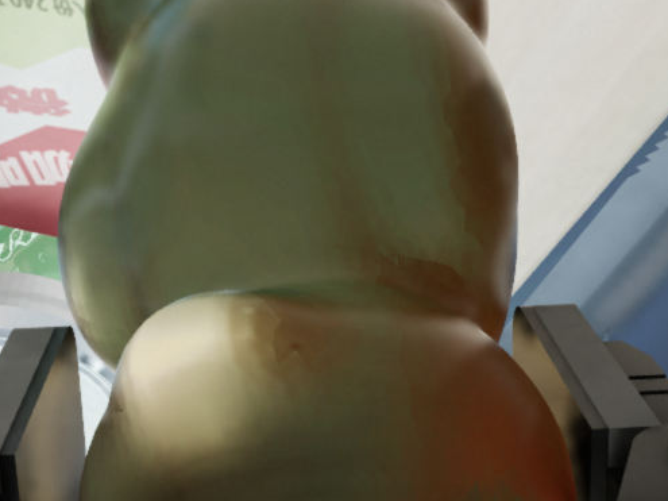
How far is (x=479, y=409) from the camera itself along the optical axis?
0.384 feet

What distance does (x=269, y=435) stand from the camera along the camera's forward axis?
11.1 centimetres

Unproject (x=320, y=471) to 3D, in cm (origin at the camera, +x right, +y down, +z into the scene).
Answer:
(-0.1, 1.9, 11.0)

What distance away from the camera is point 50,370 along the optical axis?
0.448ft

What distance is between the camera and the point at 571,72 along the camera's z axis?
35.7 centimetres

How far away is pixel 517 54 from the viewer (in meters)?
0.351

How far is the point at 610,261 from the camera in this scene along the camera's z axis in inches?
26.08

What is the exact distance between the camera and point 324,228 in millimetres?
133

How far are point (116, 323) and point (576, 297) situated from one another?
0.560m

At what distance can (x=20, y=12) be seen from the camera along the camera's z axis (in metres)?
0.276

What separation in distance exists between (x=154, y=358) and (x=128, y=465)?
0.011m

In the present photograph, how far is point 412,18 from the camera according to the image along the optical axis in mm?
147

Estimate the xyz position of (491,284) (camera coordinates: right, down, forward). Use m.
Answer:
(0.018, 0.004, 0.144)

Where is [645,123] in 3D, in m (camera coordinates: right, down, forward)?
(0.091, -0.037, 0.374)
